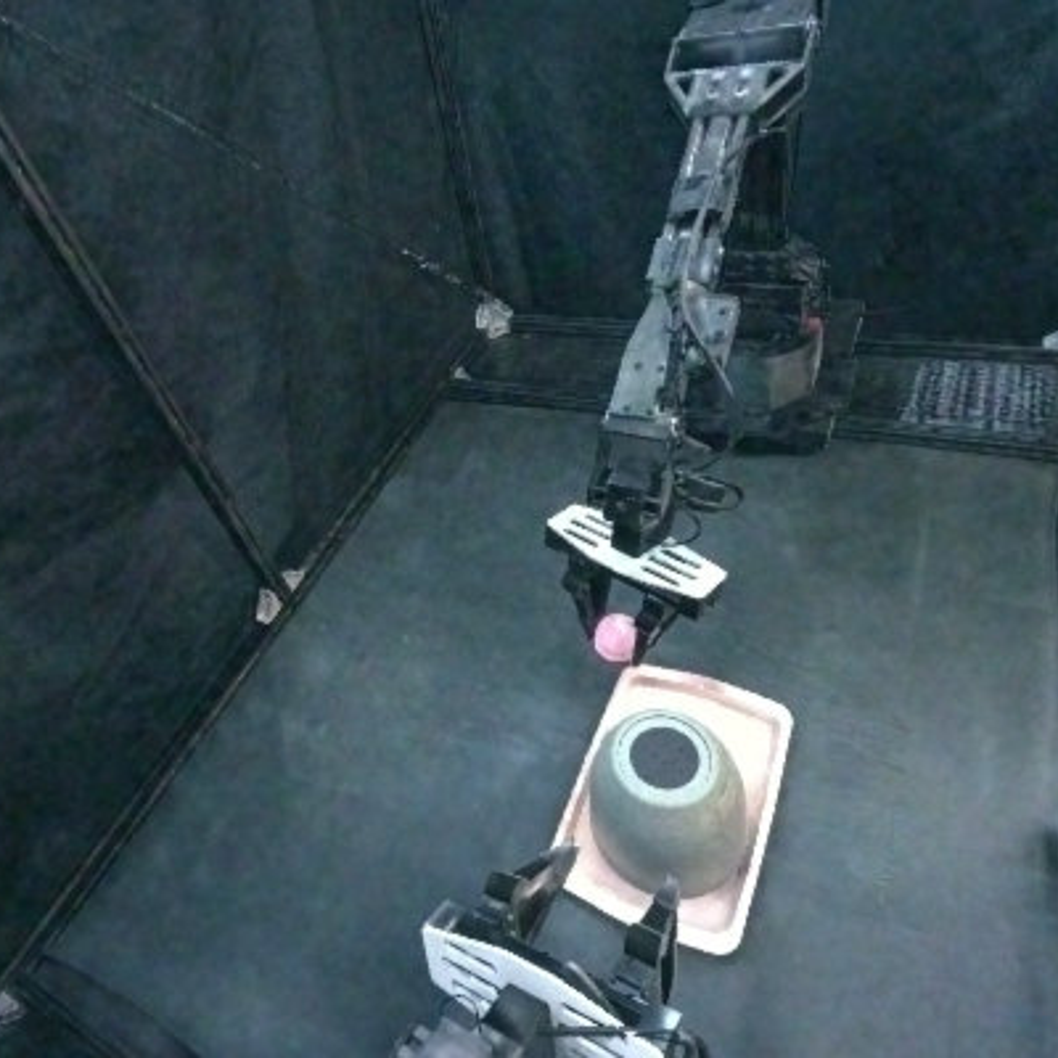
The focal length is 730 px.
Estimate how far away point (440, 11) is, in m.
0.908
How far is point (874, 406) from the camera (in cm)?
87.0
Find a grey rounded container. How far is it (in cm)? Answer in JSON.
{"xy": [670, 765], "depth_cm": 52.2}
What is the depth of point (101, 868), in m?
0.698
